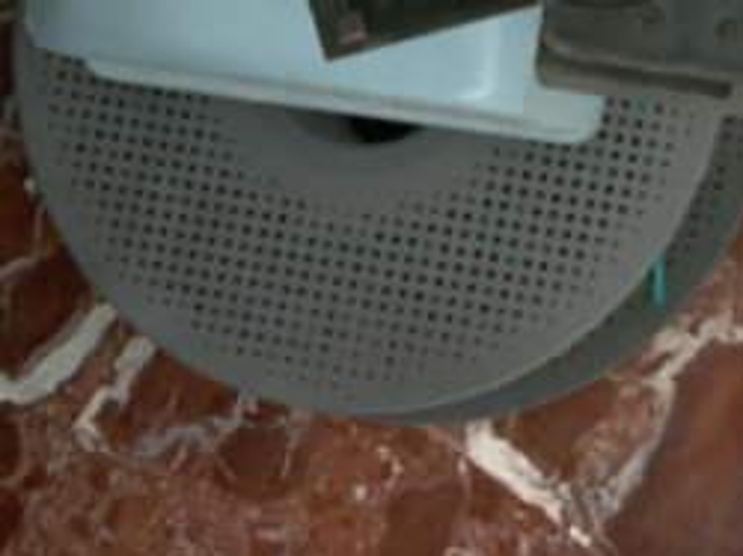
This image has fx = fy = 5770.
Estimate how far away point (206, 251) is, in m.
1.551
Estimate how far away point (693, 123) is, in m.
1.519
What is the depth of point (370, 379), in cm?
153.8
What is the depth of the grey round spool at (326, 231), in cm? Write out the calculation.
Actual span ≈ 18.3 cm
Endpoints: (36, 184), (697, 292)
Span in the image = √((697 − 36)² + (292 − 184)²) = 670 px
Distance = focal length × actual span / span in the image = 5770 × 18.3 / 670 = 157.6 cm
